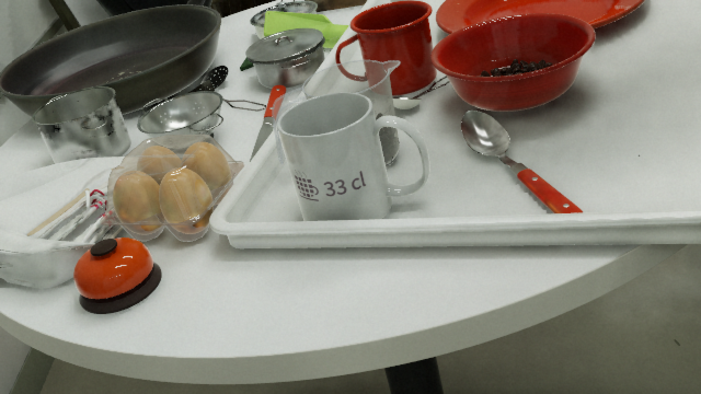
Depth estimate for the spoon at (x=489, y=130), please.
1. 39.4 cm
2. 78.5 cm
3. 19.7 cm
4. 9.9 cm
=> 2
Depth estimate for the red bowl at (x=560, y=36), please.
1. 209.1 cm
2. 87.8 cm
3. 135.4 cm
=> 2
Depth estimate for the lidded metal cookware at (x=313, y=36), please.
1. 104.4 cm
2. 10.0 cm
3. 47.8 cm
4. 21.9 cm
=> 1
Depth estimate for the surface at (x=541, y=2), please.
1. 107.3 cm
2. 163.3 cm
3. 248.4 cm
4. 70.6 cm
=> 1
Depth estimate for the white mug at (x=341, y=140), please.
1. 107.5 cm
2. 175.5 cm
3. 40.4 cm
4. 65.9 cm
=> 4
Depth estimate for the steel pot at (x=87, y=120), please.
1. 91.1 cm
2. 44.9 cm
=> 1
